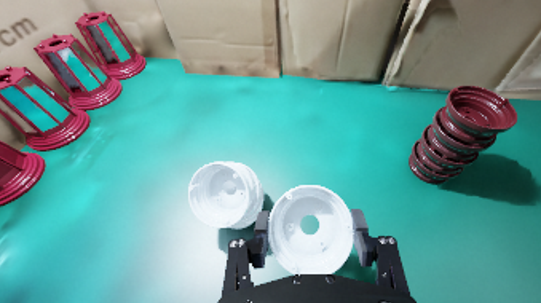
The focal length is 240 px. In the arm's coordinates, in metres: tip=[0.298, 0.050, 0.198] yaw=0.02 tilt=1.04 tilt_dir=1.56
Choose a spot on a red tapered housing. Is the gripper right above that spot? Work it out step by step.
Red tapered housing: at (5, 171)
Where the gripper would land: (304, 257)
Gap right in the picture ≈ -0.344 m
Gap up in the picture ≈ 0.083 m
Picture right, in the arm's axes = (cos(yaw), sin(yaw)) = (cos(0.02), sin(0.02)) = (1.000, 0.020)
Picture up, in the arm's axes = (-sin(yaw), cos(yaw)) = (-0.020, 1.000)
Move = gap right × picture right + gap up × picture up = -0.344 × (1.000, 0.020) + 0.083 × (-0.020, 1.000) = (-0.346, 0.076) m
Target = tip + move = (0.298, 0.050) + (-0.346, 0.076) = (-0.048, 0.126) m
Distance to move = √((-0.346)² + 0.076²) = 0.354 m
Lined up (within 0.02 m)? 0.354 ≥ 0.02, so no
